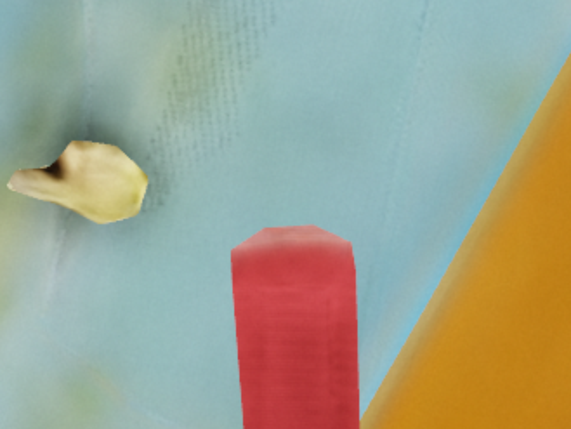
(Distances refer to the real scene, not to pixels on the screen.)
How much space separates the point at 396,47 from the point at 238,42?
0.022 m

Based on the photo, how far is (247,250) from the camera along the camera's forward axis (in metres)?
0.109

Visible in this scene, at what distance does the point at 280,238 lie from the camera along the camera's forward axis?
11.0cm

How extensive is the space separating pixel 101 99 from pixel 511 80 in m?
0.058

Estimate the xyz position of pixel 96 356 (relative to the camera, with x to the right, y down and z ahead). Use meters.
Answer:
(-0.028, 0.021, 0.231)

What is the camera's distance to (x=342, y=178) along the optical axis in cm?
21.7

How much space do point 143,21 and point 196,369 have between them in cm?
5.0

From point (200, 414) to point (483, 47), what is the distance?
0.066 m

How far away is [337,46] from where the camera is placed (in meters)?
0.216

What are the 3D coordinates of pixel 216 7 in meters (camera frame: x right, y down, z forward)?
(-0.010, -0.028, 0.220)

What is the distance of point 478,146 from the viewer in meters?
0.212

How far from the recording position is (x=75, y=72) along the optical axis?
0.227 metres

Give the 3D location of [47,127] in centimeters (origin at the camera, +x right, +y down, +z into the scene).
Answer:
(-3.4, -1.2, 22.9)

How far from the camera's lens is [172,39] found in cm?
22.2

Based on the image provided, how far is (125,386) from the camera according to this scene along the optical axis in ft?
0.754

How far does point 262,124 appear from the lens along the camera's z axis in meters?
0.220
